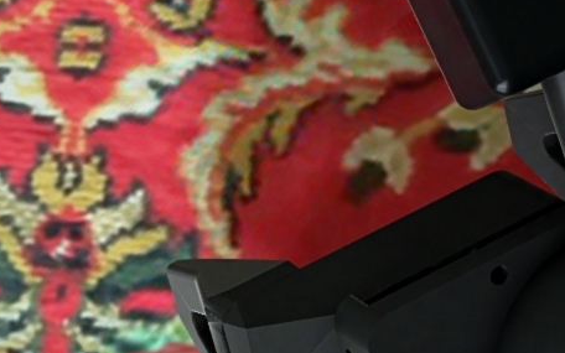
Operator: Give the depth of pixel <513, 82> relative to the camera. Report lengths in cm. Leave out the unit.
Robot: 52.9
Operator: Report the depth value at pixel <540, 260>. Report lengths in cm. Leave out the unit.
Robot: 56.8
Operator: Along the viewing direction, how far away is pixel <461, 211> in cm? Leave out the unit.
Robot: 58.2
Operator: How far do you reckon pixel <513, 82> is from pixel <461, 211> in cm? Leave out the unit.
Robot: 5.8
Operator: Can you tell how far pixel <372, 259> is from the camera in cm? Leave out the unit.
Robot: 57.4
